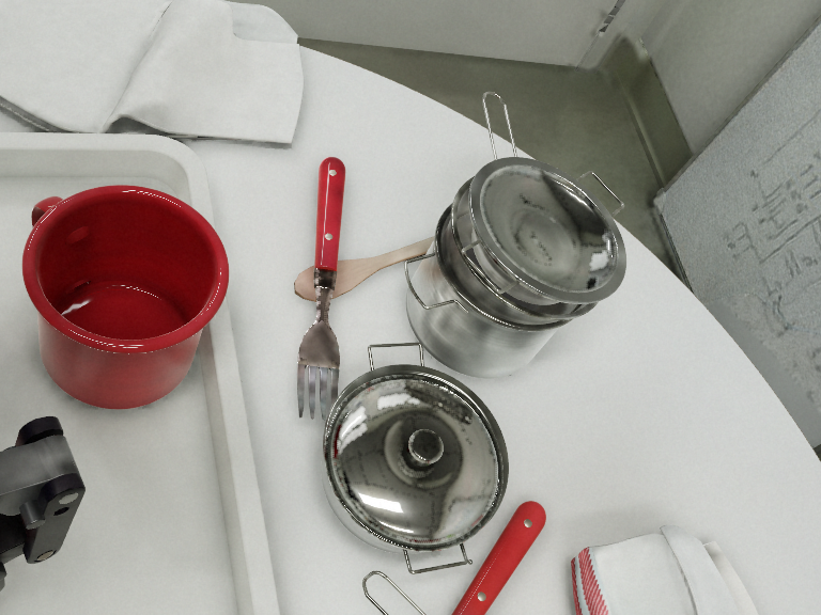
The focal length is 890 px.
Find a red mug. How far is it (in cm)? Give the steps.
Position in the image: (125, 262)
Edge pixels: (108, 185), (152, 402)
Span in the image = sqrt((152 - 108)**2 + (402 - 185)**2) = 221 px
Real span ~ 11.0 cm
Distance = focal length * real span / span in the image = 890 * 11.0 / 221 = 44.3 cm
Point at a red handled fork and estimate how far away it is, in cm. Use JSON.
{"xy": [327, 237], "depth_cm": 53.8}
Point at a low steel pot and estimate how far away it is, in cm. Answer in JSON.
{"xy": [469, 393], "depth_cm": 48.1}
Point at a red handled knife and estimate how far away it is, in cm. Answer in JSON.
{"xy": [525, 519], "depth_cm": 48.2}
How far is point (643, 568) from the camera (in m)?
0.465
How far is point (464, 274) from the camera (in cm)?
47.6
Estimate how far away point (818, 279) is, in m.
1.393
